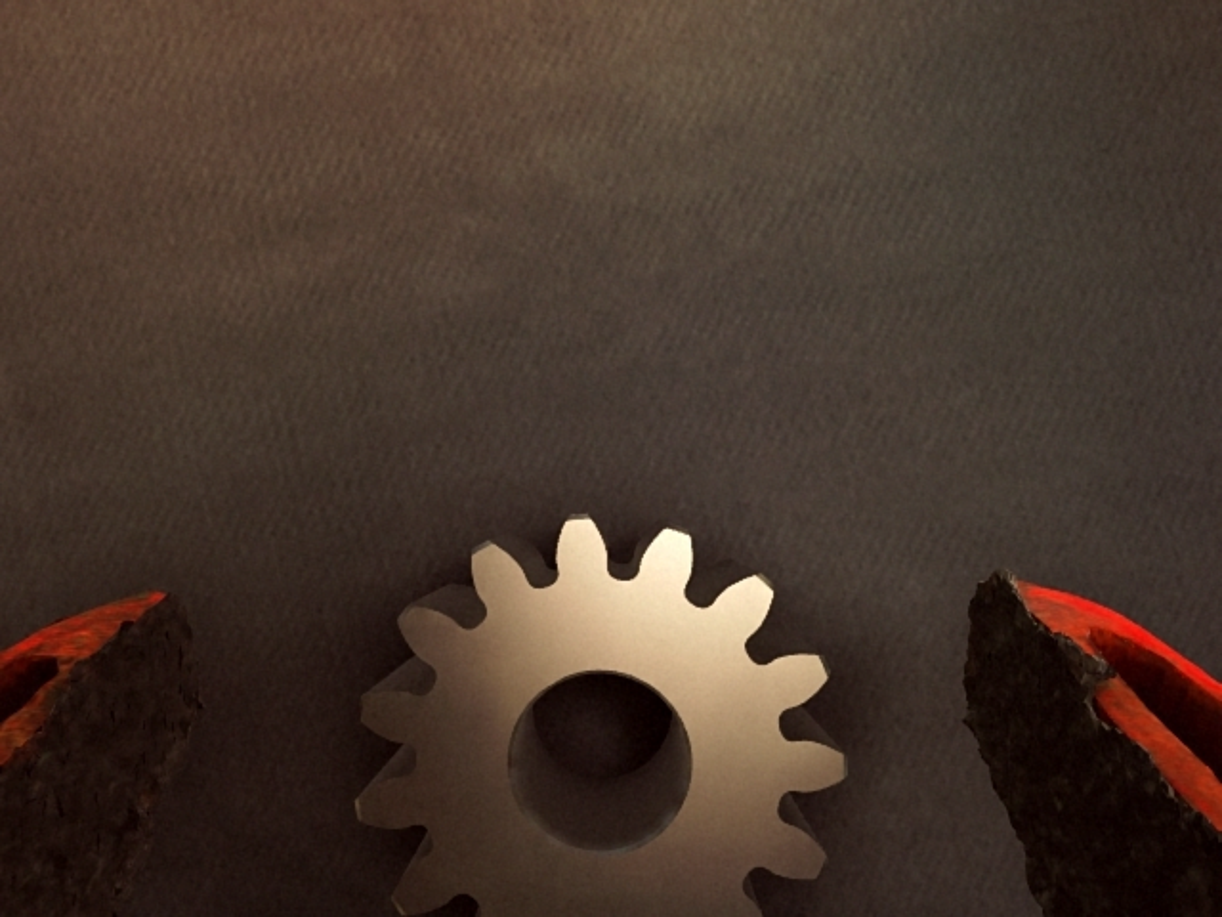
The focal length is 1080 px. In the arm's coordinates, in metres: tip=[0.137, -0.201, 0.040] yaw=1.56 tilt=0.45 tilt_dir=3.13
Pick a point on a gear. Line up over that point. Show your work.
Gear: pixel (512, 799)
Going straight down, the gripper lands at: (571, 676)
Gap right in the picture ~ -0.005 m
Gap up in the picture ~ -0.010 m
Picture right, in the arm's axes = (cos(yaw), sin(yaw)) = (cos(1.56), sin(1.56)) = (0.011, 1.000)
Picture up, in the arm's axes = (-sin(yaw), cos(yaw)) = (-1.000, 0.011)
Move = gap right * picture right + gap up * picture up = -0.005 * (0.011, 1.000) + (-0.010) * (-1.000, 0.011) = (0.010, -0.005) m
New position = tip + move = (0.137, -0.201) + (0.010, -0.005) = (0.147, -0.206) m
Length of the move = sqrt(0.010**2 + (-0.005)**2) = 0.011 m
Lined up already (within 0.02 m)? 0.011 < 0.02, so yes
